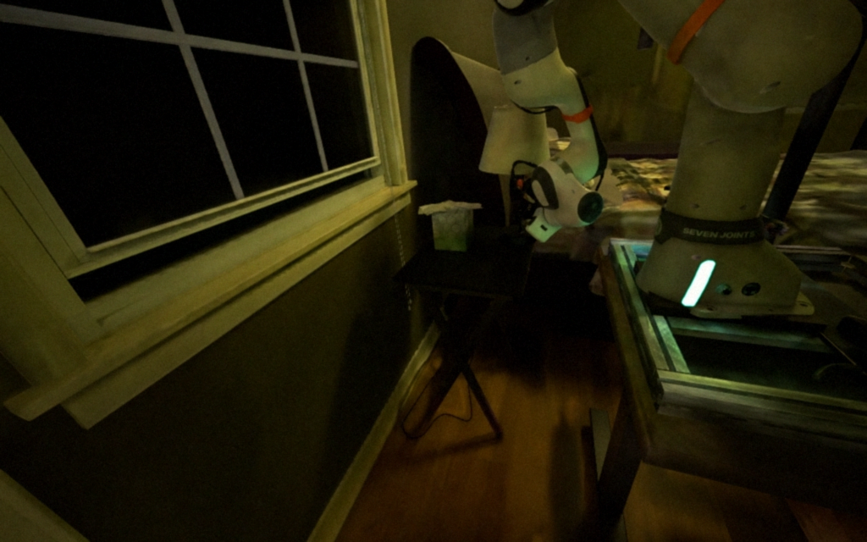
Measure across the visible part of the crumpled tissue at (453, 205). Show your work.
Actual size: about 17.9 cm
Edges: (419, 209), (473, 203)
Size in the image = sqrt((473 - 419)^2 + (209 - 203)^2) = 54 px
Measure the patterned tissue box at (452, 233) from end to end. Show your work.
Actual size: about 13.4 cm
Edges: (452, 210), (452, 250)
Size in the image = 250 - 210 = 40 px
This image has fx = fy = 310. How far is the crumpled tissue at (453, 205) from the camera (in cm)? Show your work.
Distance from the camera = focal length * actual size / size in the image = 310 * 17.9 / 54 = 102.8 cm
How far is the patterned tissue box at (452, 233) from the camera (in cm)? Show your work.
Distance from the camera = focal length * actual size / size in the image = 310 * 13.4 / 40 = 103.8 cm
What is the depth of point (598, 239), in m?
1.266
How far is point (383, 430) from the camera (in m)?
1.166
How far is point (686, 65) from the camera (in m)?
0.395
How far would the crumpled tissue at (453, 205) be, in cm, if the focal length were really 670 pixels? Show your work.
Distance from the camera = focal length * actual size / size in the image = 670 * 17.9 / 54 = 222.1 cm
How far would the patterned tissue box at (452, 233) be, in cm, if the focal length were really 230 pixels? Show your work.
Distance from the camera = focal length * actual size / size in the image = 230 * 13.4 / 40 = 77.0 cm
